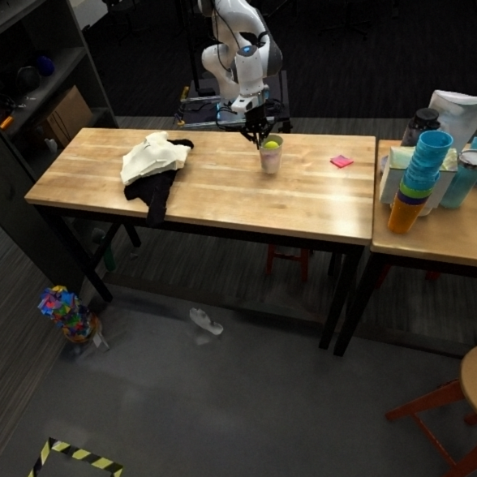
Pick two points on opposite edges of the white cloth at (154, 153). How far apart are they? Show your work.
True size ≈ 30.6 cm
Endpoints: (122, 164), (183, 145)
Apparent size = √((183 − 122)² + (164 − 145)²) = 64 px
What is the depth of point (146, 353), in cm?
215.0
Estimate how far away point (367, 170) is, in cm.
135.2
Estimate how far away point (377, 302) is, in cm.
206.2
